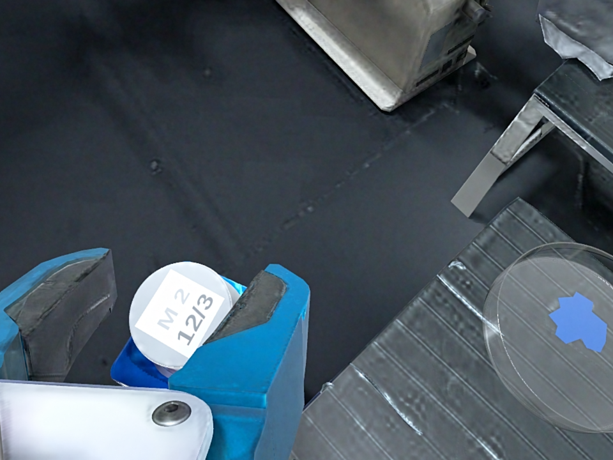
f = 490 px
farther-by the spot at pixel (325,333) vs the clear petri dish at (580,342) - 15 centimetres
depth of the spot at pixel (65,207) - 41 centimetres
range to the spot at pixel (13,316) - 15 centimetres
